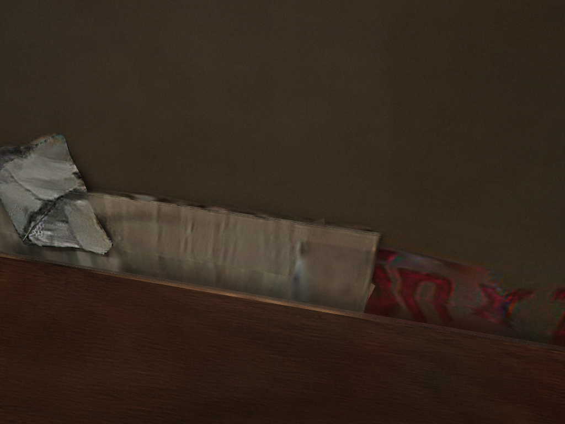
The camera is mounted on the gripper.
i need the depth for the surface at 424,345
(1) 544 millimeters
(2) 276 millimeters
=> 2
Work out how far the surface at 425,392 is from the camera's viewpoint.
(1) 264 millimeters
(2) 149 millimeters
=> 1
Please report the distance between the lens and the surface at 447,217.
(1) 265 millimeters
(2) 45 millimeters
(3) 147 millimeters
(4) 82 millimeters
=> 1
